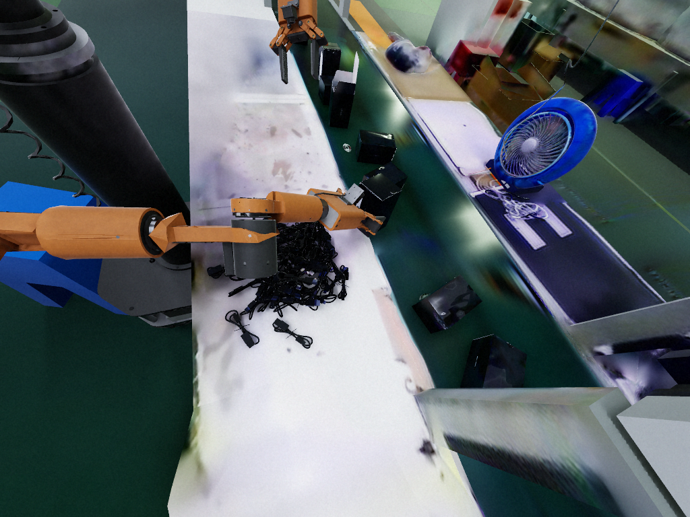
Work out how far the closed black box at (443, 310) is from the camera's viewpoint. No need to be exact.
Around 47 centimetres.

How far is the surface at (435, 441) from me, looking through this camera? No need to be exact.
Looks like 40 centimetres.

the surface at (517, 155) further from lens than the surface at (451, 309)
Yes.

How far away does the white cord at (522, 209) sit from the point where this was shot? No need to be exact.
Depth: 77 centimetres.

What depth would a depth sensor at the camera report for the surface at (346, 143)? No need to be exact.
81 centimetres, roughly.

